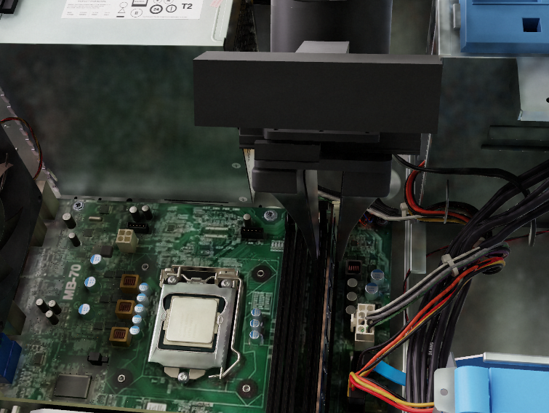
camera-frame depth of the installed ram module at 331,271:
45 centimeters.
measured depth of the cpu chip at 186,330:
46 centimeters.
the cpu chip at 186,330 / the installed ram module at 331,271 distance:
9 centimeters.
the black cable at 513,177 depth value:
41 centimeters.
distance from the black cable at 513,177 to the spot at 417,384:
12 centimeters.
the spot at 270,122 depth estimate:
29 centimeters.
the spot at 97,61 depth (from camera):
42 centimeters.
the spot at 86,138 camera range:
48 centimeters.
